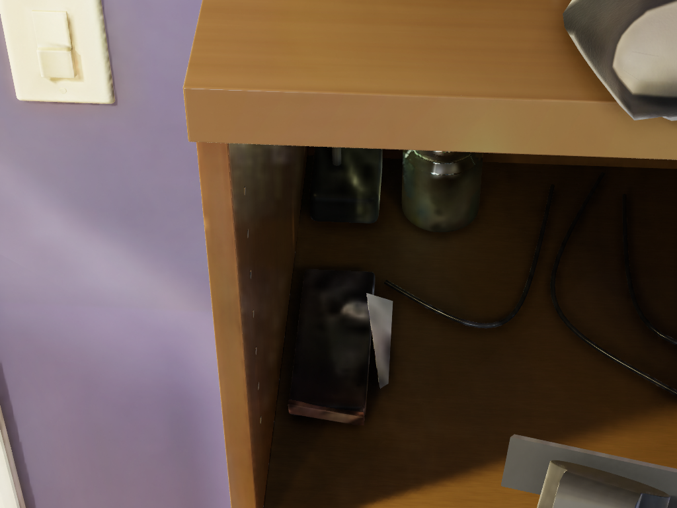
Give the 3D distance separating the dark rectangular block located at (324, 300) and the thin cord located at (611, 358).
20.6 centimetres
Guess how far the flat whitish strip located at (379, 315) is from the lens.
113.0 centimetres
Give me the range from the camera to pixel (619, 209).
122.2 centimetres
